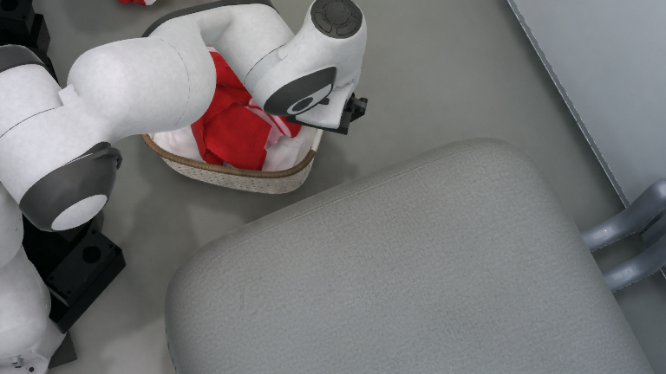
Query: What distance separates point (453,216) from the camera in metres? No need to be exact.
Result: around 1.6 meters
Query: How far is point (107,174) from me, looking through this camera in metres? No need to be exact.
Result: around 1.2 meters
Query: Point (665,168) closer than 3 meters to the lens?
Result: yep
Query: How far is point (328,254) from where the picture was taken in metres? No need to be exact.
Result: around 1.6 meters
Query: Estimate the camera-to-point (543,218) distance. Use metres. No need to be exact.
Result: around 1.6 meters
